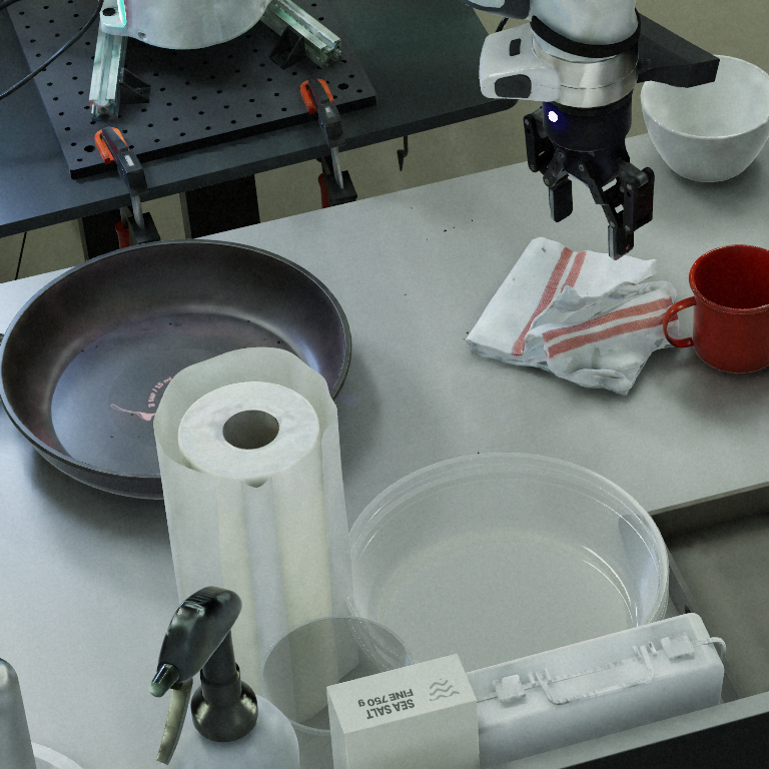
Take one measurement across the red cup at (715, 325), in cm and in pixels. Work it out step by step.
Actual size ≈ 10.6 cm
Endpoints: (715, 248), (715, 368)
Apparent size = 368 − 248 = 120 px
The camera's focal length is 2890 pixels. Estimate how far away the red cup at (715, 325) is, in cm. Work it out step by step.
Depth = focal length × actual size ÷ apparent size = 2890 × 10.6 ÷ 120 = 255.3 cm
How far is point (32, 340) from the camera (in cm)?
259.7
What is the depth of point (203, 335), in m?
2.628
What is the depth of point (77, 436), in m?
2.541
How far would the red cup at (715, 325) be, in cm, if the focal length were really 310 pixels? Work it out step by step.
Depth = focal length × actual size ÷ apparent size = 310 × 10.6 ÷ 120 = 27.4 cm
